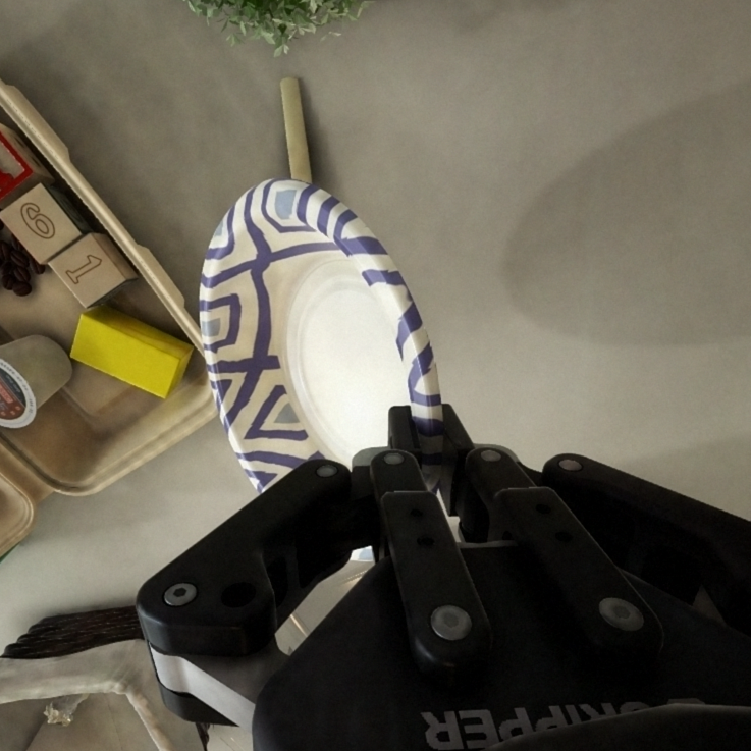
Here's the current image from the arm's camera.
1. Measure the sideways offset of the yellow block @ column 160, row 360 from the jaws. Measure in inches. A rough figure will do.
The sideways correction needed to align the end effector with the yellow block @ column 160, row 360 is 5 inches to the left.
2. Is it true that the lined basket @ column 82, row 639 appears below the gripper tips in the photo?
Yes.
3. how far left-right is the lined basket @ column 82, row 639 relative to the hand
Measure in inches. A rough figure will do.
The lateral move that lines the hand up with the lined basket @ column 82, row 639 is 9 inches to the left.
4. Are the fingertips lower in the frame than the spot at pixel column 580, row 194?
Yes.
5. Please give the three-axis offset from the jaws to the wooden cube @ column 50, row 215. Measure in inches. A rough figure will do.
For the tool tip to get to the wooden cube @ column 50, row 215, move it 7 inches to the left, 2 inches up and 6 inches forward.
